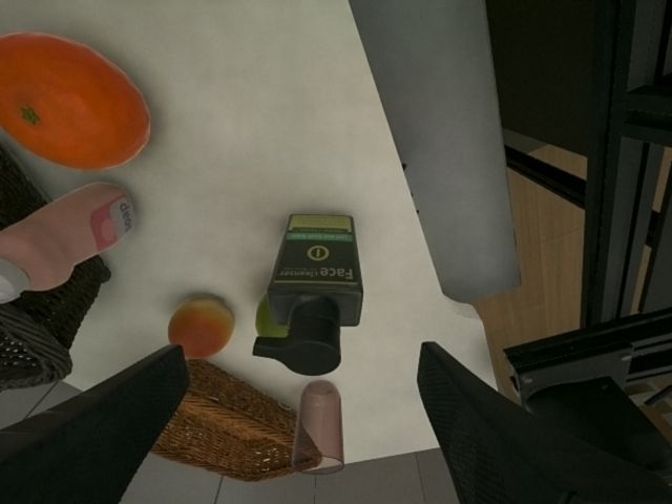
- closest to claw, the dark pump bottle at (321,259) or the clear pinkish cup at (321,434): The dark pump bottle
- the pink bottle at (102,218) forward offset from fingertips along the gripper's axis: 10.2 centimetres
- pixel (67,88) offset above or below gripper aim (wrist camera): Up: 12.3 centimetres
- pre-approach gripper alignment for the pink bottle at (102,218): Left: 16.3 centimetres / up: 4.8 centimetres
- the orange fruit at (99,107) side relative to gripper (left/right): Left
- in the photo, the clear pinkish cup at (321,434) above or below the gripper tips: Below
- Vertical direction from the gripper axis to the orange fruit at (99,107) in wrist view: Up
